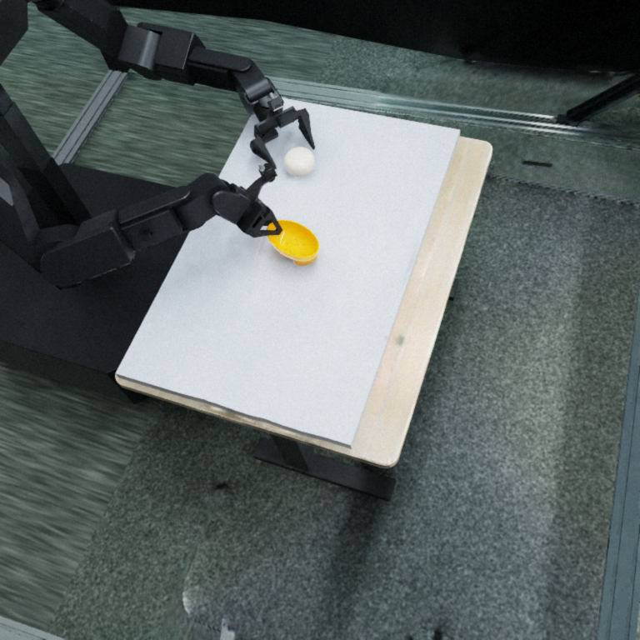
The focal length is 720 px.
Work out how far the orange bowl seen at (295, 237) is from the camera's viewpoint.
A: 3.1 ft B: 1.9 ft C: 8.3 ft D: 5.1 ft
D
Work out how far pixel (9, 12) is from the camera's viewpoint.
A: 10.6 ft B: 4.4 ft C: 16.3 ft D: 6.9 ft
B
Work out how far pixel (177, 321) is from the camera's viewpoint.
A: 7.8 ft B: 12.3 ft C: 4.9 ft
C
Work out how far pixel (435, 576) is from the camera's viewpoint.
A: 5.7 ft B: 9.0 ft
A
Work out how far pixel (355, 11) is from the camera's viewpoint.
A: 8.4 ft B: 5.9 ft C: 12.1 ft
A
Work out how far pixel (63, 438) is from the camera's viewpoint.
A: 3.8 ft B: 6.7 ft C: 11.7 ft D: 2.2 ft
B
